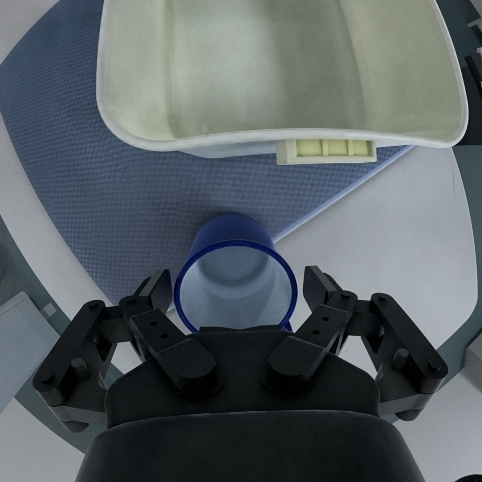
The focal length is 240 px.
Give the straight-line distance between pixel (99,124) and the tool tip. Measure in mm.
Answer:
191 mm.
Give the straight-line distance between pixel (372,238) and the tool tip. Measure in mm.
Answer:
180 mm.
Give the straight-line distance between pixel (183,209) and the tool tip. Measure in mm.
Answer:
89 mm.
